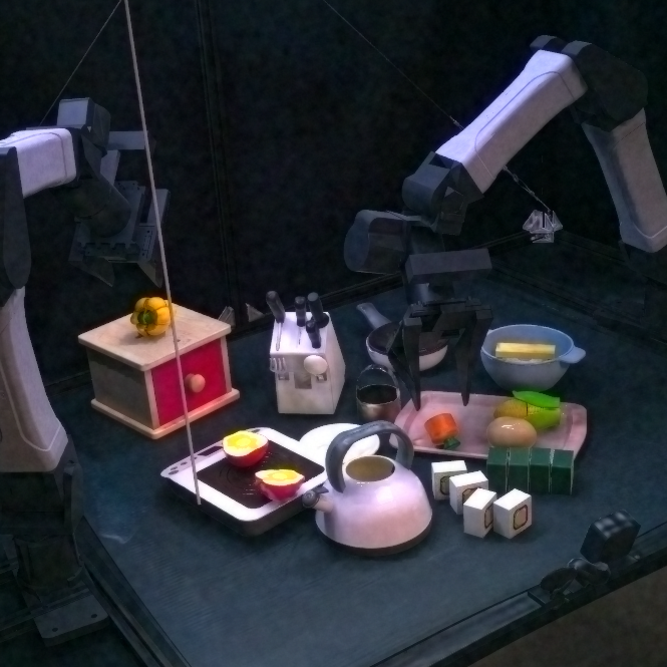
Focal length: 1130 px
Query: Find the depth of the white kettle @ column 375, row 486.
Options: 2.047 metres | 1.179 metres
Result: 1.179 metres
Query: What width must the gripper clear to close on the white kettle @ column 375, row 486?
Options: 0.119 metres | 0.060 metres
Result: 0.119 metres
